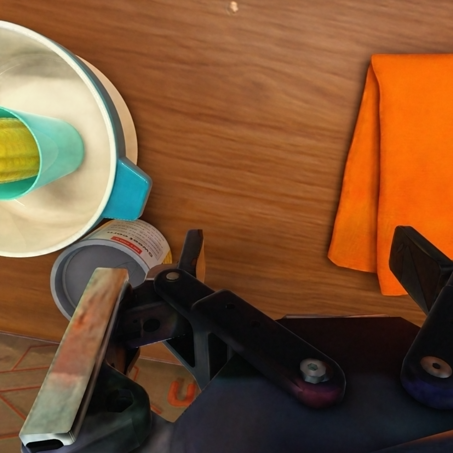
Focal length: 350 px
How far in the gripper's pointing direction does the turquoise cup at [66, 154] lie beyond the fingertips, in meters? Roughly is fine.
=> Looks like 0.05 m.
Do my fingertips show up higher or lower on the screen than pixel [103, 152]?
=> The fingertips are lower in the frame.
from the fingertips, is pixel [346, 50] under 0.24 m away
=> yes
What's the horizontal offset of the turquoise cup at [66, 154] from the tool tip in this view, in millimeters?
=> That's 130 mm left.
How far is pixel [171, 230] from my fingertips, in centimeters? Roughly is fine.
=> 11 cm from the fingertips.
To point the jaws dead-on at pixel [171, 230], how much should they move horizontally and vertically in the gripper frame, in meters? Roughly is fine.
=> You'd move 0.07 m left and 0.03 m down.
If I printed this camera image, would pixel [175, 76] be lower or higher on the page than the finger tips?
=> Pixel [175, 76] is higher in the camera image.
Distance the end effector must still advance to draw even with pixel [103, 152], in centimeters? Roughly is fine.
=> Estimated 8 cm.
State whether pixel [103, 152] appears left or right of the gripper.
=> Going by the photo, left.
